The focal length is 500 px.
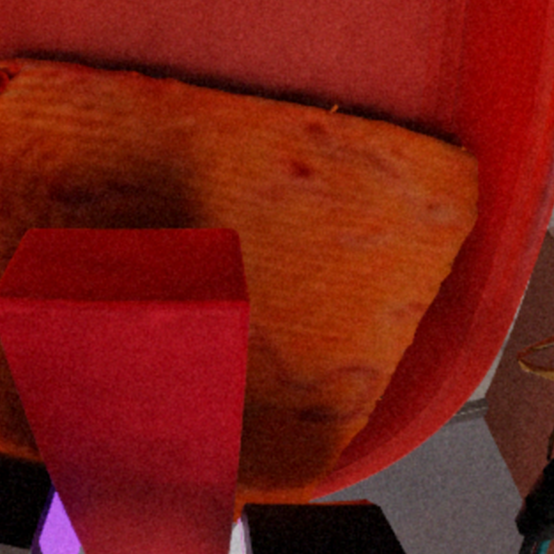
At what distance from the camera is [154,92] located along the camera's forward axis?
0.066m

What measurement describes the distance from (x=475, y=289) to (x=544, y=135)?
0.107ft

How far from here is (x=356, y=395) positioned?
0.316 feet

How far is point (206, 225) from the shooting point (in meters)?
0.073

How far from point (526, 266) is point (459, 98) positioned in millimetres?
34

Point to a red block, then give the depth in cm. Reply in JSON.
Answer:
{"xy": [169, 370], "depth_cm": 4.9}

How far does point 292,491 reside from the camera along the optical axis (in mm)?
111

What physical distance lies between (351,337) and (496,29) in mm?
58

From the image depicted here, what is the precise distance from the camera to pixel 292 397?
9.3cm

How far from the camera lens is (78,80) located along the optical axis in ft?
0.206

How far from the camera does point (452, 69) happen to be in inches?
3.16

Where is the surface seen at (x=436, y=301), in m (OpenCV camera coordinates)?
(0.034, 0.006, 0.104)

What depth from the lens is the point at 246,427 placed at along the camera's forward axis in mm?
95

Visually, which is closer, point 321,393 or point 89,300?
point 89,300

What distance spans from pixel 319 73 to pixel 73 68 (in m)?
0.040

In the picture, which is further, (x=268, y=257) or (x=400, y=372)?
(x=400, y=372)

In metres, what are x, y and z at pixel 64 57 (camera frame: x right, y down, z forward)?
(-0.034, -0.034, 0.069)
